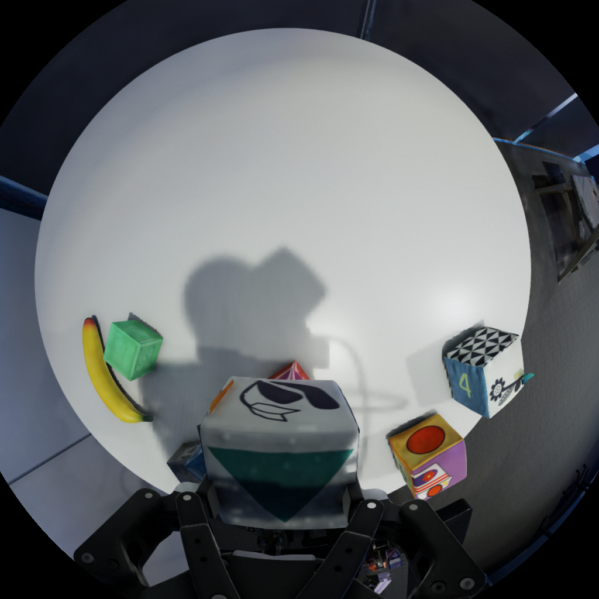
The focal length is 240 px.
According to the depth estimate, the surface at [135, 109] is 285 millimetres from the camera.
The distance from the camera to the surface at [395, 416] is 276 millimetres.
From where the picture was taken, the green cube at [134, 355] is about 225 millimetres away.
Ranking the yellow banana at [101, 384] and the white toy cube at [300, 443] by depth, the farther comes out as the yellow banana.
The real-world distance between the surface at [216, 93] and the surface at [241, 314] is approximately 382 millimetres.
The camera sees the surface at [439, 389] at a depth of 276 millimetres.
